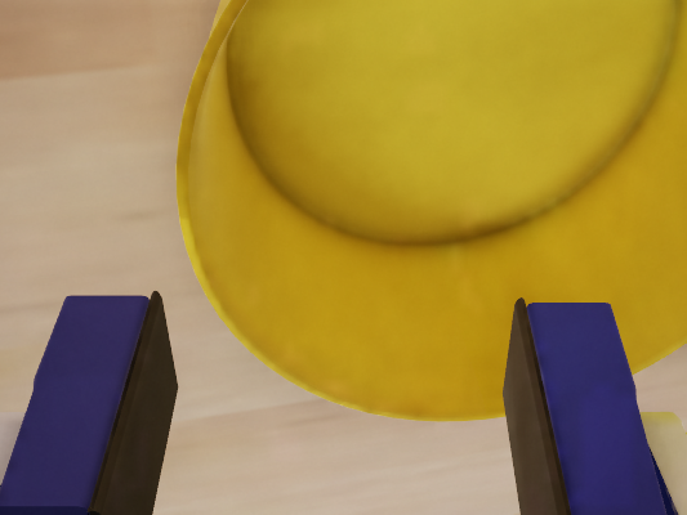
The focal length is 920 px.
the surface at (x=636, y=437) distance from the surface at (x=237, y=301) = 8.5 centimetres
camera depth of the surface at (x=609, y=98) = 20.5 centimetres
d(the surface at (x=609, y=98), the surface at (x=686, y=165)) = 2.3 centimetres
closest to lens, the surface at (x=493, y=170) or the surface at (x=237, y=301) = The surface at (x=237, y=301)
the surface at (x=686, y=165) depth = 19.7 centimetres
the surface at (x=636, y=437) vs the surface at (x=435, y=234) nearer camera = The surface at (x=636, y=437)
